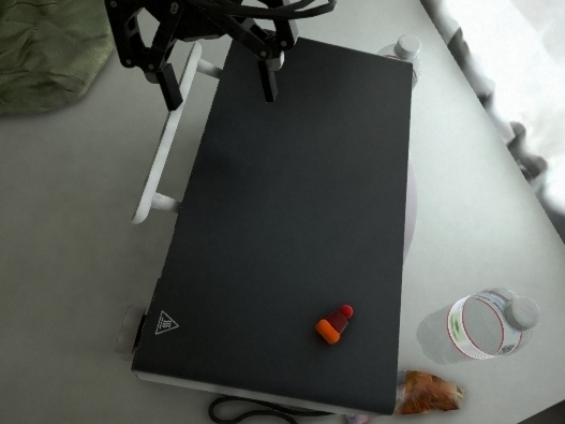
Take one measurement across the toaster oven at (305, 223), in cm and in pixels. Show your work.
Actual size ≈ 26.2 cm
Edge pixels: (137, 202), (412, 237)
Size in the image = sqrt((412 - 137)^2 + (237 - 202)^2) = 277 px
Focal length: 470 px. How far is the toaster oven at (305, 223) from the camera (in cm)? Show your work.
Depth = focal length * actual size / size in the image = 470 * 26.2 / 277 = 44.5 cm
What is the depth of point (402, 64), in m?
0.51
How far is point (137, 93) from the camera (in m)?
0.68
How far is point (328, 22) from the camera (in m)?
0.81
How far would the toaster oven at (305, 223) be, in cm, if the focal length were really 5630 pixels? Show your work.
Depth = focal length * actual size / size in the image = 5630 * 26.2 / 277 = 532.5 cm
